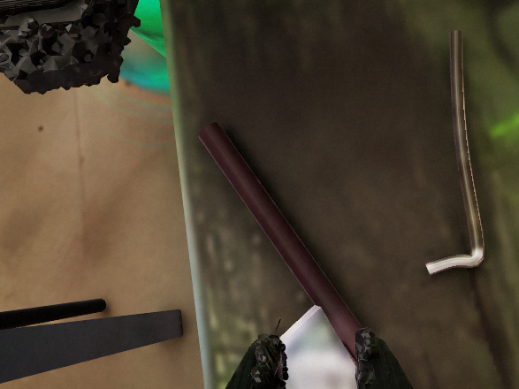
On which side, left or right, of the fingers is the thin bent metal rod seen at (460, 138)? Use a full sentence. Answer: To reach the thin bent metal rod seen at (460, 138), the hand has to go right.
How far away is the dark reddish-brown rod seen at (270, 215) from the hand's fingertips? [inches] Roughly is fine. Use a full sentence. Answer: The separation between the fingertips and the dark reddish-brown rod seen at (270, 215) measures 3 inches.
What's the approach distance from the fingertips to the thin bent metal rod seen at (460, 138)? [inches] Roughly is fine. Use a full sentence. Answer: Looking down the gripper's axis, the fingertips are behind the thin bent metal rod seen at (460, 138) by 4 inches.
